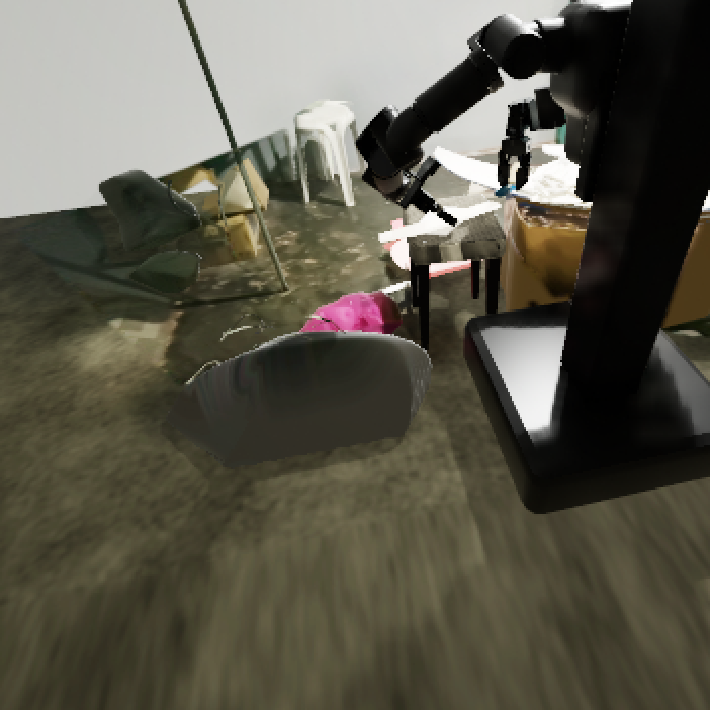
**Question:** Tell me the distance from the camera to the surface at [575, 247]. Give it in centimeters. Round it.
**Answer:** around 149 centimeters

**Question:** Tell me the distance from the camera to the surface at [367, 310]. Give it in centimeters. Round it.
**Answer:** around 183 centimeters

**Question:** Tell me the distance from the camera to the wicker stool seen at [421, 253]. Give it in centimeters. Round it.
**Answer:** around 148 centimeters

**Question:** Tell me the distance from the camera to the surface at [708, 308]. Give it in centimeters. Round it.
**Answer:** around 169 centimeters

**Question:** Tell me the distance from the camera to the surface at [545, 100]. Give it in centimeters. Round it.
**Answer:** around 122 centimeters

